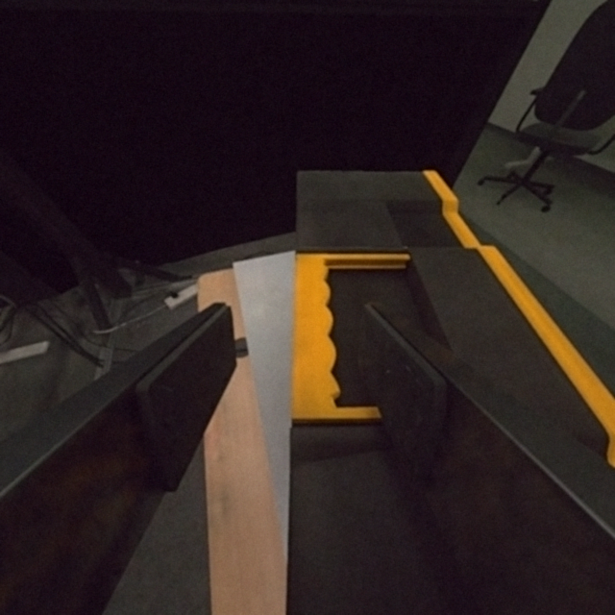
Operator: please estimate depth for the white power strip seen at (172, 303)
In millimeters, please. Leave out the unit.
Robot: 1272
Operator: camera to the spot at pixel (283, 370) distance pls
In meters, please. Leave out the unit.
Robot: 0.431
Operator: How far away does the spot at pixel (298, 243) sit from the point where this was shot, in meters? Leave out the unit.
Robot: 0.178
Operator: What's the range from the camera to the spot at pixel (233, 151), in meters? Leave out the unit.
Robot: 1.120
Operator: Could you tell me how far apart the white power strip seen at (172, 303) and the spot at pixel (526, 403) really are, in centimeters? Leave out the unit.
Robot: 146.1
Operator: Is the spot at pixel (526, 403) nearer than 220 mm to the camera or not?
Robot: Yes.
